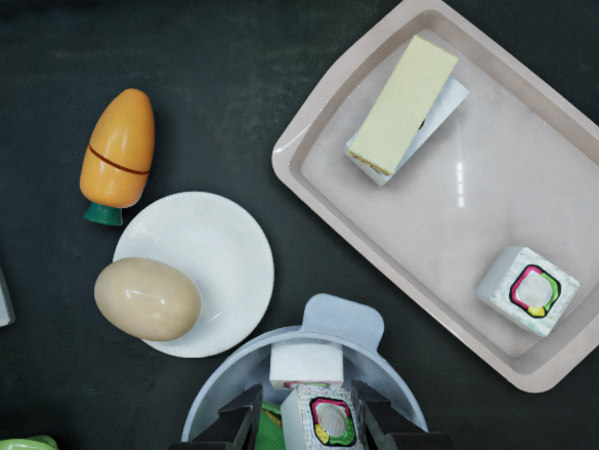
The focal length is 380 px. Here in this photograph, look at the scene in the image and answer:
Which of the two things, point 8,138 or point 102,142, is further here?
point 8,138

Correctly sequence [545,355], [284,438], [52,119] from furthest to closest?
[52,119], [545,355], [284,438]

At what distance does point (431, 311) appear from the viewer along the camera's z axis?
0.223 m

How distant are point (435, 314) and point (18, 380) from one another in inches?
10.30

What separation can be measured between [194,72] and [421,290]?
0.199 metres

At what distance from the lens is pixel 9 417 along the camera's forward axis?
244mm

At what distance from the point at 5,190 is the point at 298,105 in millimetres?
198

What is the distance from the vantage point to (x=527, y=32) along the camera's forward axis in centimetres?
24.1

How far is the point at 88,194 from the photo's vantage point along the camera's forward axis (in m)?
0.216

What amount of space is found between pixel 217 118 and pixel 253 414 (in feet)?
0.569

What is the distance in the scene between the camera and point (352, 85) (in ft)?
0.782

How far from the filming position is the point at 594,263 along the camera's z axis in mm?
233

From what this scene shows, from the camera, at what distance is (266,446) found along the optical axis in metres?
0.196

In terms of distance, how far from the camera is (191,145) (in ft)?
0.808

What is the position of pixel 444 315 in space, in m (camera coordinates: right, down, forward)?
(0.085, 0.053, 0.223)

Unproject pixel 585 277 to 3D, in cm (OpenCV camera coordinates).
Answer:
(17.5, 3.2, 23.2)
